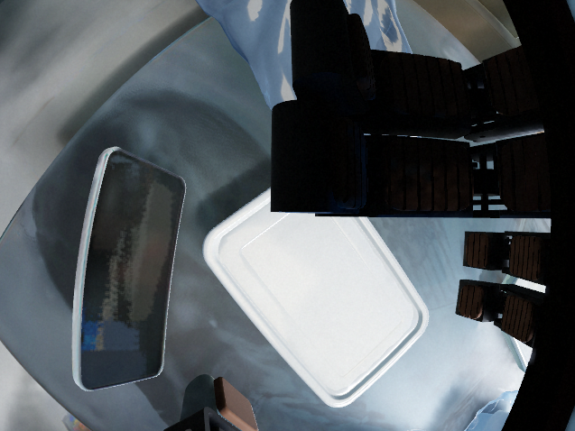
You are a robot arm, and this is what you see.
Q: Let me know the depth of the phone @ (134,272). [centimetres] No need to be exact. Return JSON.
A: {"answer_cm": 16}
Q: What is the distance between the camera and point (163,328) (centimetres)? No need to be exact. Return JSON.
A: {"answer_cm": 18}
Q: Which one is deeper in the image, point (479,112) or point (516,36)? Return JSON.
A: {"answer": "point (516,36)"}
Q: How far is point (421,98) from me, looking through this camera (centimetres)? No need to be exact. Return JSON.
A: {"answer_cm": 6}
